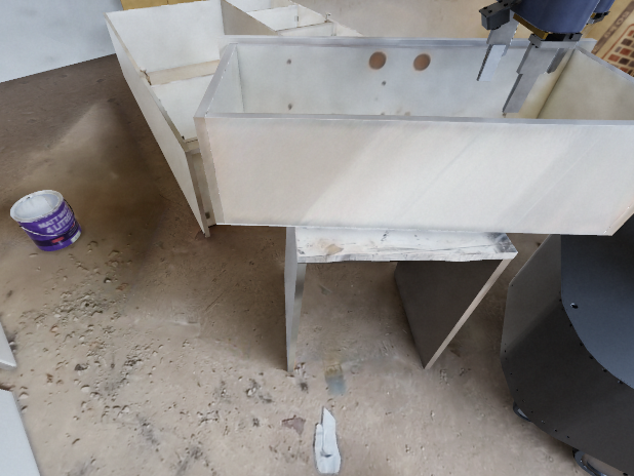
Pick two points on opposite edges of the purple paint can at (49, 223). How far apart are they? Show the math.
Actual span: about 24.7 cm
Opposite edges: (27, 195), (68, 246)
Apparent span = sqrt((68 - 27)^2 + (246 - 195)^2) = 65 px
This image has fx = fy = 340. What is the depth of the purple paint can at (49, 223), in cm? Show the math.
Distance = focal length * actual span / apparent span = 340 * 24.7 / 65 = 129.2 cm
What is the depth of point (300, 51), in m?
0.757
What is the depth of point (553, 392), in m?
0.728
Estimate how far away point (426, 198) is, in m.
0.604
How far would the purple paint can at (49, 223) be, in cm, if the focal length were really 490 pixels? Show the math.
Distance = focal length * actual span / apparent span = 490 * 24.7 / 65 = 186.2 cm
